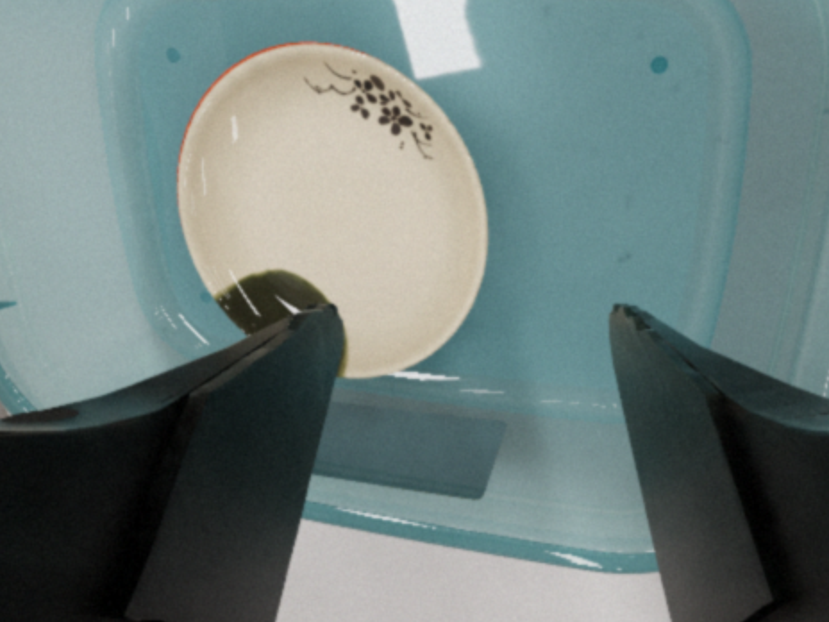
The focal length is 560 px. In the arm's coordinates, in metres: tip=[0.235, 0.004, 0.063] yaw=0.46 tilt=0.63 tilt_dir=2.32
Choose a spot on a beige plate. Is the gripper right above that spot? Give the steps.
Beige plate: at (320, 179)
Where the gripper would land: (544, 207)
Gap right in the picture ≈ -0.100 m
Gap up in the picture ≈ 0.013 m
Picture right, in the arm's axes = (cos(yaw), sin(yaw)) = (cos(0.46), sin(0.46)) = (0.896, 0.444)
Picture up, in the arm's axes = (-sin(yaw), cos(yaw)) = (-0.444, 0.896)
Move = gap right · picture right + gap up · picture up = -0.100 · (0.896, 0.444) + 0.013 · (-0.444, 0.896) = (-0.095, -0.033) m
Target = tip + move = (0.235, 0.004) + (-0.095, -0.033) = (0.140, -0.029) m
Length of the move = √((-0.095)² + (-0.033)²) = 0.101 m
Lined up (within 0.02 m)? 0.101 ≥ 0.02, so no
